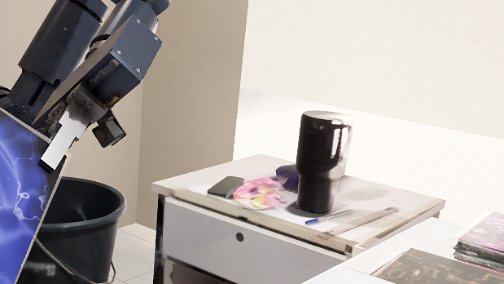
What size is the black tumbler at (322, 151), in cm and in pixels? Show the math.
Actual size ≈ 22.0 cm
Edge pixels: (312, 212), (329, 111)
Size in pixels = √((329 − 312)² + (212 − 111)²) = 102 px
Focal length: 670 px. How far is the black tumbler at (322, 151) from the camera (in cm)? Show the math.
Depth = focal length × actual size ÷ size in pixels = 670 × 22.0 ÷ 102 = 144.5 cm
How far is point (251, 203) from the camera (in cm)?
143.4
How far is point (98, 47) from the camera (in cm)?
73.8
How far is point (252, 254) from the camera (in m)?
1.446
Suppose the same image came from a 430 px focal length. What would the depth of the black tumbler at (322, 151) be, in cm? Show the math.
Depth = focal length × actual size ÷ size in pixels = 430 × 22.0 ÷ 102 = 92.7 cm
